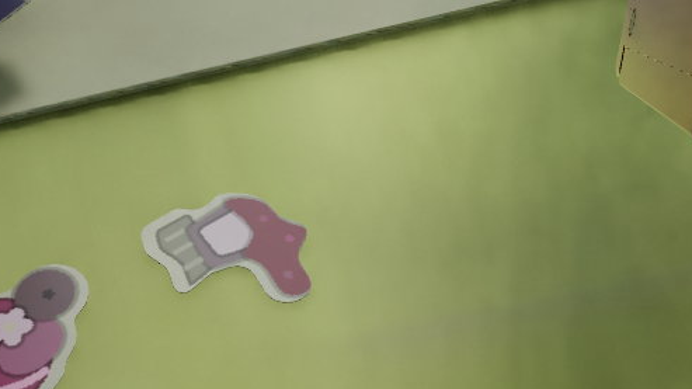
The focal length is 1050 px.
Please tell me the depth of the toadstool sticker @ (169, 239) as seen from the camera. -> Maybe 0.203 m.
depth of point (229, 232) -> Somewhere near 0.205 m.
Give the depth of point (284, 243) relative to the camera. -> Close to 0.204 m.
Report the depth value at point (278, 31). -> It's roughly 0.243 m from the lens.
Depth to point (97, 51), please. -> I'd say 0.234 m.
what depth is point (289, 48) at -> Close to 0.240 m.
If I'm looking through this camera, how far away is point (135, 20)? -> It's roughly 0.242 m from the lens.
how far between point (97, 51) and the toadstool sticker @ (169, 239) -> Roughly 0.056 m.
